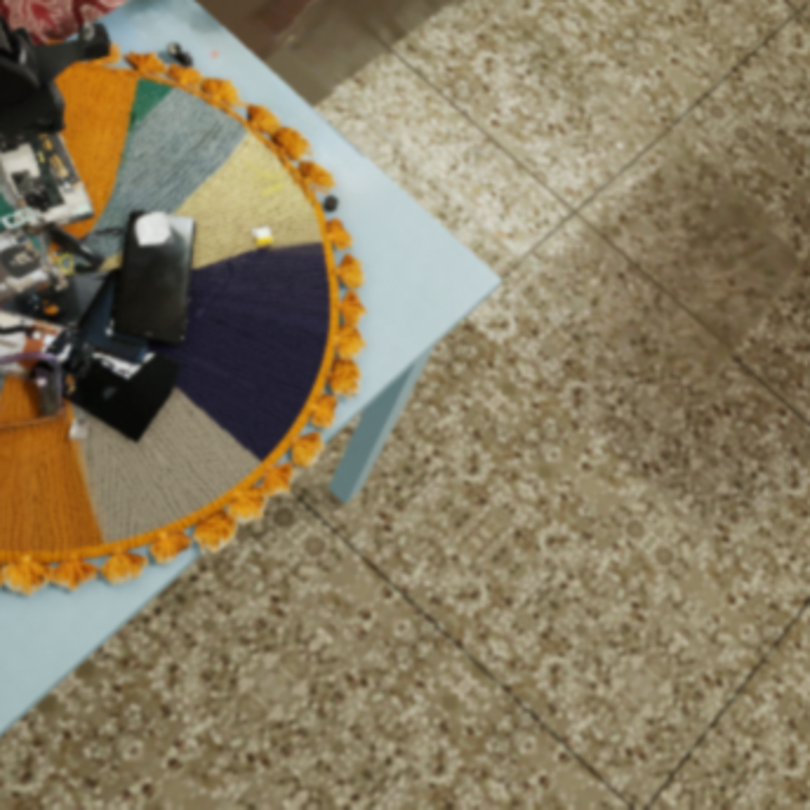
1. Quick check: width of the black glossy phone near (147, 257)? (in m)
0.07 m
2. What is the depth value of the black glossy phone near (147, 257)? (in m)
1.71 m
